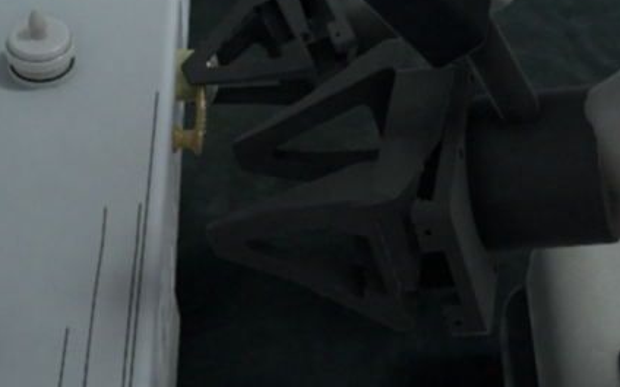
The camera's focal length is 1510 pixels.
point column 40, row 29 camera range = 644mm
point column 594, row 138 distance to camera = 508mm
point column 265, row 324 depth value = 1157mm
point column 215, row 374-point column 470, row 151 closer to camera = Point column 470, row 151
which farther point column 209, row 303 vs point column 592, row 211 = Point column 209, row 303
